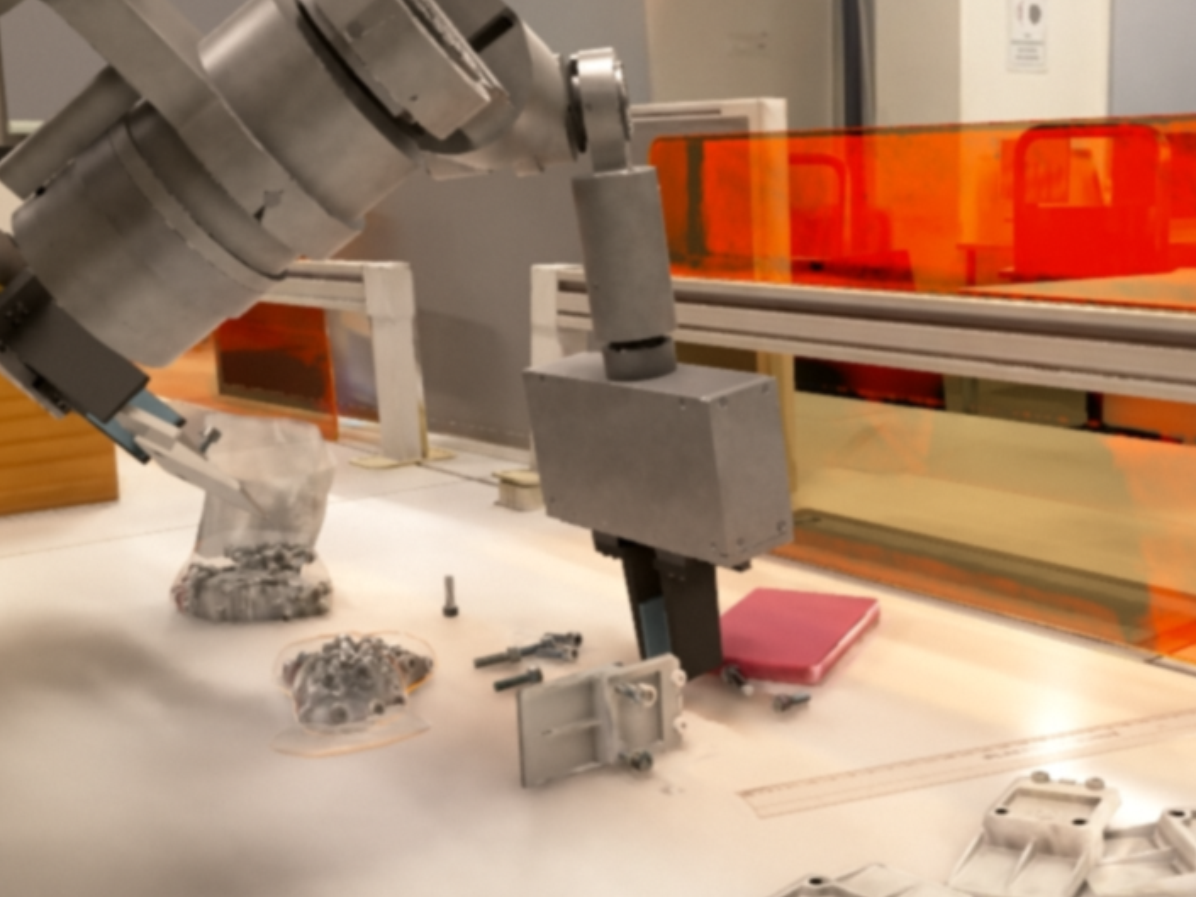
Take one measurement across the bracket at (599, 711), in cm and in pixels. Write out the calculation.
Real span: about 4.7 cm
Edges: (594, 666), (607, 766)
Span in the image = sqrt((607 - 594)^2 + (766 - 666)^2) = 101 px
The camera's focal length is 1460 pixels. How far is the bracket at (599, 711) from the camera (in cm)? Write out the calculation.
Distance = focal length * real span / span in the image = 1460 * 4.7 / 101 = 67.9 cm
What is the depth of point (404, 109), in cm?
44.4
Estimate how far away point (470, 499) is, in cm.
125.5
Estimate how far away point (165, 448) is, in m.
0.687
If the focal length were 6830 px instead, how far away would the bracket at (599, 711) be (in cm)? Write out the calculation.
Distance = focal length * real span / span in the image = 6830 * 4.7 / 101 = 317.8 cm
